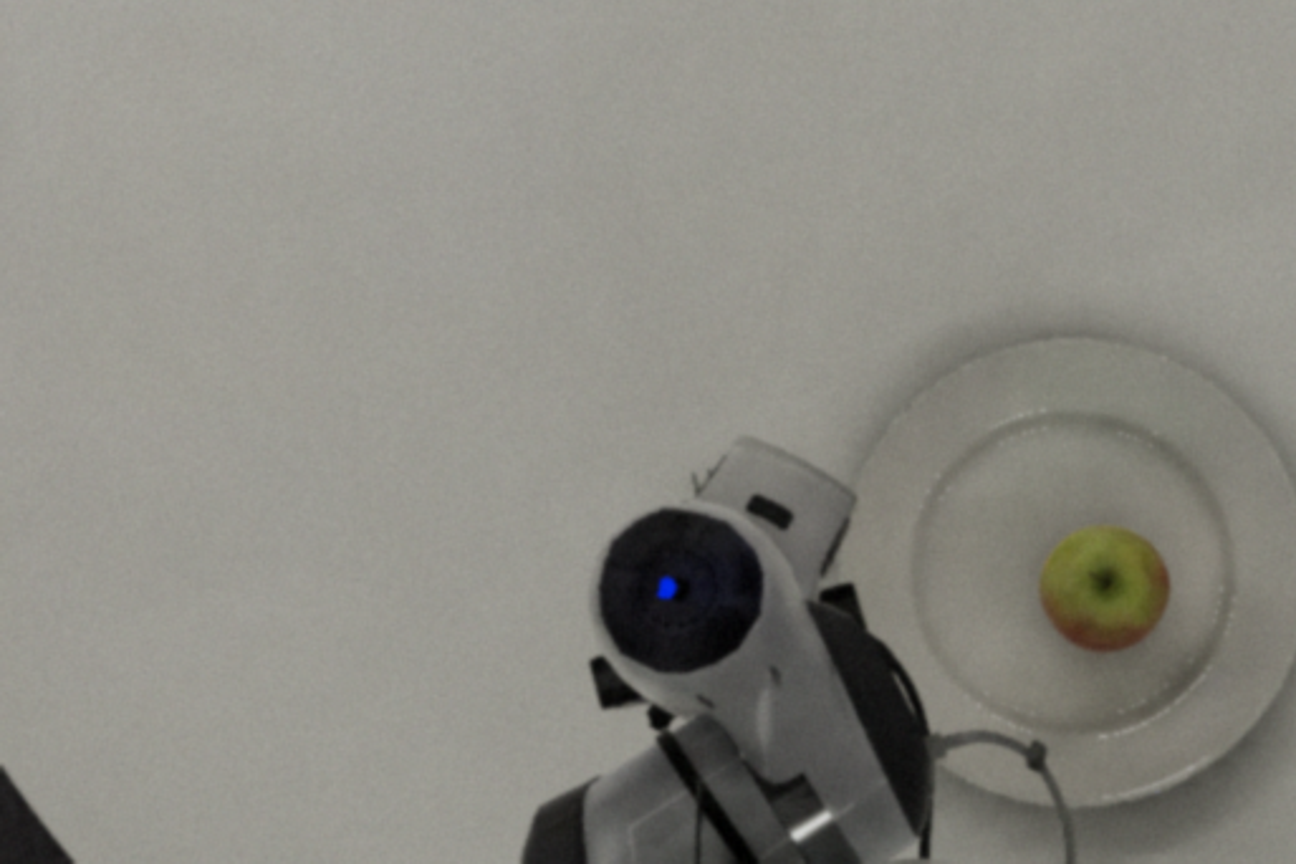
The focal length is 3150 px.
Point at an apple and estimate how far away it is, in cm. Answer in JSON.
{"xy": [1082, 577], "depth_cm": 165.5}
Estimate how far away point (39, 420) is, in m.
1.80
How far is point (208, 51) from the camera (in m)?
1.82
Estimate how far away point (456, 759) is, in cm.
174.5
